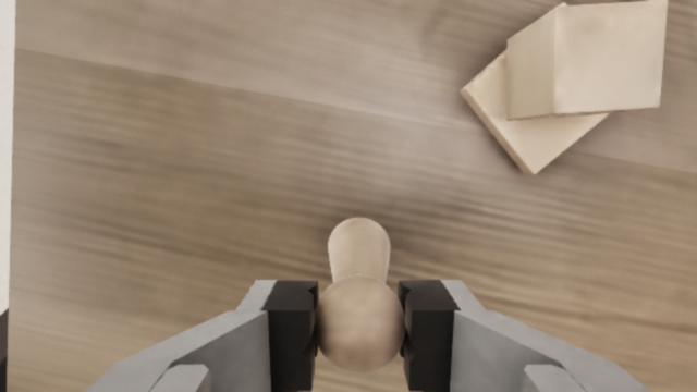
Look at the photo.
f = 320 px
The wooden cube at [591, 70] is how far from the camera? 9.3 centimeters
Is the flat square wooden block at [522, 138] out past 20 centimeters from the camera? no
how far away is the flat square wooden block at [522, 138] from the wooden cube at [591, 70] 3.6 centimeters
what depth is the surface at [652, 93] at 9.4 centimeters
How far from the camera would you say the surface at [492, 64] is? 12.2 centimeters
